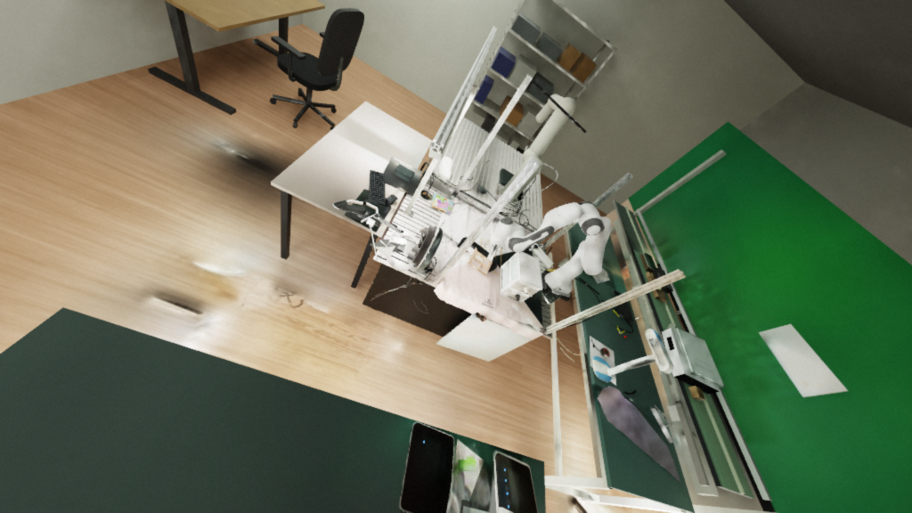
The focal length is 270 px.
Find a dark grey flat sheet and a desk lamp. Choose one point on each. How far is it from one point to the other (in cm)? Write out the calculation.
Dark grey flat sheet: at (398, 184), depth: about 182.1 cm
Desk lamp: at (662, 360), depth: about 144.3 cm
Gap across the image: about 180.6 cm
Depth gap = 182.1 - 144.3 = 37.8 cm
Total distance = sqrt(gap across the image^2 + depth gap^2) = sqrt(180.6^2 + 37.8^2) = 184.5 cm
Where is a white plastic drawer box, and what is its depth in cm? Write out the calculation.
Pixel: (517, 281)
Edge pixels: (500, 277), (541, 277)
Apparent size = 541 - 500 = 41 px
Actual size: about 26.0 cm
Depth = focal length * actual size / apparent size = 270 * 26.0 / 41 = 171.2 cm
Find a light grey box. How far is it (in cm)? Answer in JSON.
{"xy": [672, 343], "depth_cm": 165.7}
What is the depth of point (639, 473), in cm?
144.0
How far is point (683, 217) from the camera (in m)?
2.331
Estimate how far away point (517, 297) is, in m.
1.642
